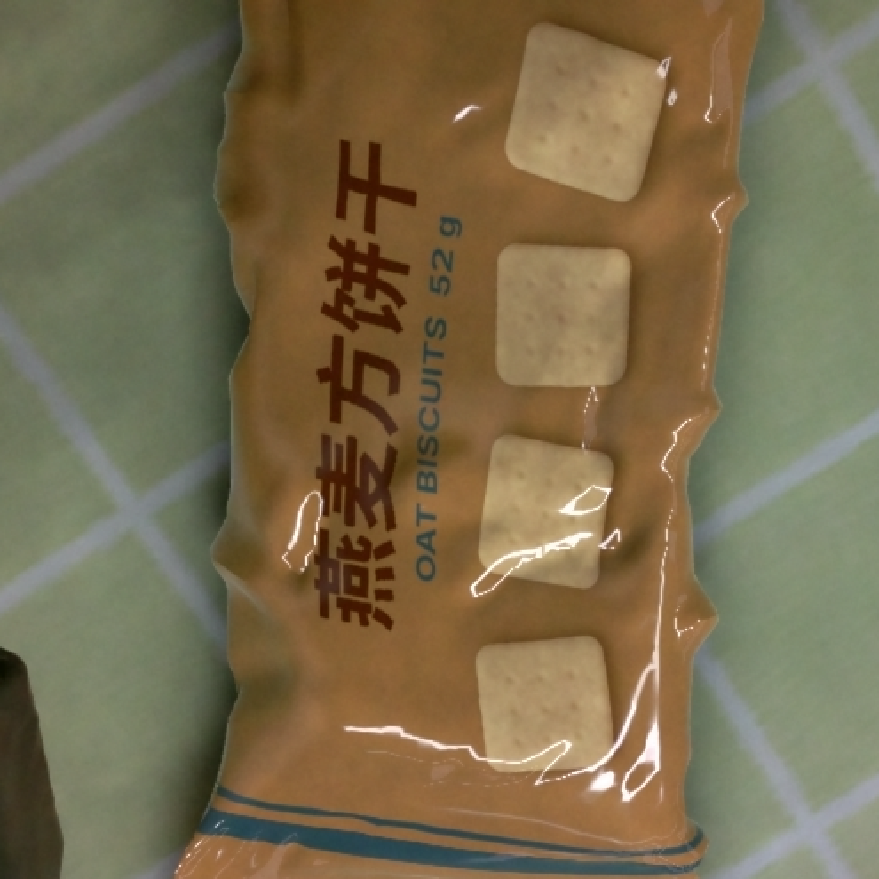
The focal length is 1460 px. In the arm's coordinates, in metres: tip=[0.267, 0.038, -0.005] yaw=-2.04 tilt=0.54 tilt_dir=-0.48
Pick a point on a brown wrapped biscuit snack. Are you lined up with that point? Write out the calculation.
Brown wrapped biscuit snack: pixel (524, 393)
Spot straight below the gripper: (506, 545)
Error right in the image ≈ 0.002 m
Error up in the image ≈ 0.017 m
Image right, in the arm's axes = (cos(yaw), sin(yaw)) = (cos(-2.04), sin(-2.04)) = (-0.452, -0.892)
Image up, in the arm's axes = (-sin(yaw), cos(yaw)) = (0.892, -0.452)
Move = error right × image right + error up × image up = 0.002 × (-0.452, -0.892) + 0.017 × (0.892, -0.452) = (0.014, -0.009) m
New position = tip + move = (0.267, 0.038) + (0.014, -0.009) = (0.281, 0.029) m
Length of the move = √(0.014² + (-0.009)²) = 0.017 m
Lined up (within 0.02 m)? 0.017 < 0.02, so yes
